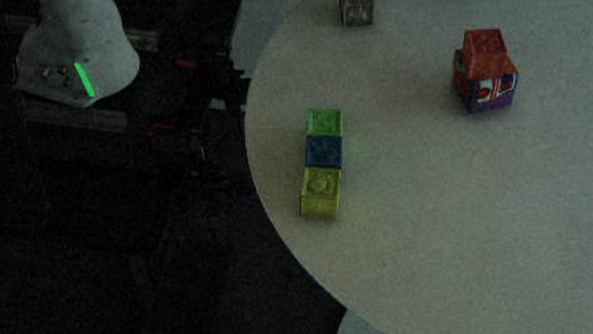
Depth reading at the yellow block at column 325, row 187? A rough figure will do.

about 43 in

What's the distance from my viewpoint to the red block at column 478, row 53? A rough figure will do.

about 45 in

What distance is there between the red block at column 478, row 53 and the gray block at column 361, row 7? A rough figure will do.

about 11 in

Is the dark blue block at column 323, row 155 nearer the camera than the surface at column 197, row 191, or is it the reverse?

the dark blue block at column 323, row 155

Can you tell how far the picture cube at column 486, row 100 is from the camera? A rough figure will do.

about 47 in

